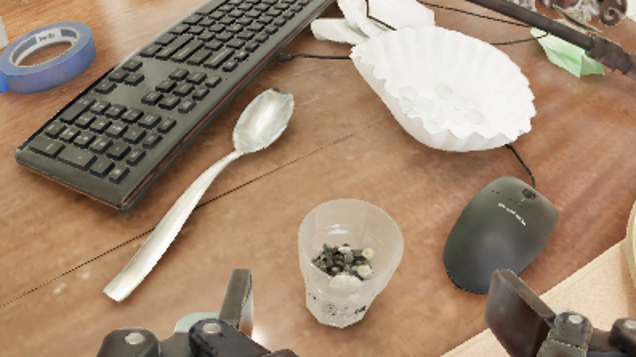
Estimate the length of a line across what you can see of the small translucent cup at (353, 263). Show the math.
True span ≈ 4.8 cm
Opposite edges: (299, 263), (398, 263)
Span in the image = 398 − 299 = 99 px
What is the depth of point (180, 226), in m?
0.29
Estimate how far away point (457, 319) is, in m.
0.27
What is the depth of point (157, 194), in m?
0.32
